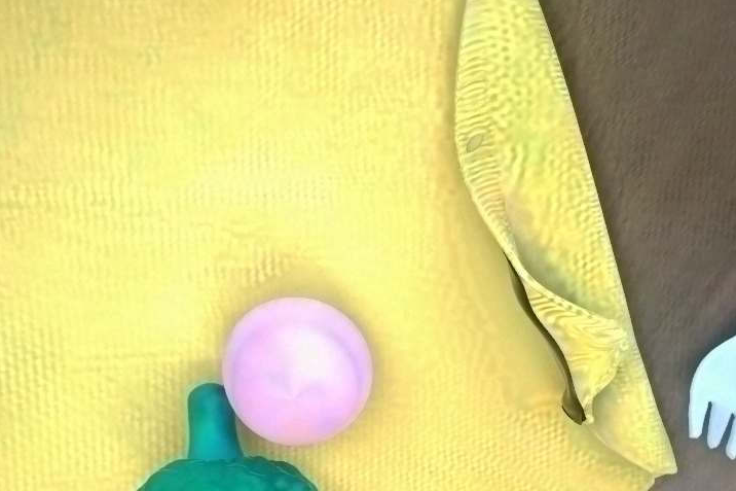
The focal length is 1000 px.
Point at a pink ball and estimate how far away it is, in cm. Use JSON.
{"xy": [277, 346], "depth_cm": 26.3}
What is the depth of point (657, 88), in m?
0.27
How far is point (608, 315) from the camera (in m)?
0.28
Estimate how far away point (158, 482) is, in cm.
27.5
